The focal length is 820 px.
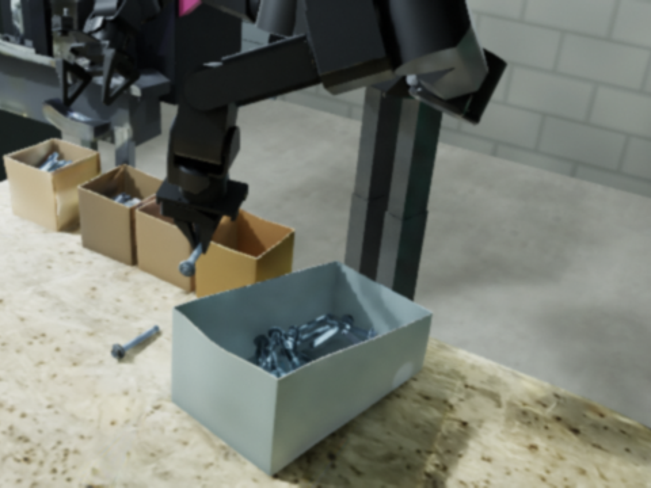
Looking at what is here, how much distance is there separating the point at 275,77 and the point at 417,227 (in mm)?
741

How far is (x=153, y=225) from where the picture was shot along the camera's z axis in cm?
124.5

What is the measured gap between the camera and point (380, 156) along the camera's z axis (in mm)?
1579

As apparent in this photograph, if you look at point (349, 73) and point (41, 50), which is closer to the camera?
point (349, 73)

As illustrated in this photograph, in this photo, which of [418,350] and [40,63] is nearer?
[418,350]

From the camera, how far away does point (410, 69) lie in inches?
35.96

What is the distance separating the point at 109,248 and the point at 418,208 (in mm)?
587

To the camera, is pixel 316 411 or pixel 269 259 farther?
pixel 269 259

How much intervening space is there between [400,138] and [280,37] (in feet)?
1.972

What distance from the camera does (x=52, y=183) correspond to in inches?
52.73

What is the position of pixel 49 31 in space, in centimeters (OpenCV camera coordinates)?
(-65.6, -50.5, 197.5)

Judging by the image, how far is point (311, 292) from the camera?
1.182 m

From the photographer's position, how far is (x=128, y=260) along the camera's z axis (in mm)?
1312

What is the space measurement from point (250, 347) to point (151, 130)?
3.659 feet

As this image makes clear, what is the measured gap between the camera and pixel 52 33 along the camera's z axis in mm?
1984

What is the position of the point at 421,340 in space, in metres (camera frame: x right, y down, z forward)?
(0.130, 0.131, 1.103)

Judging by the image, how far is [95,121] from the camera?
6.554 feet
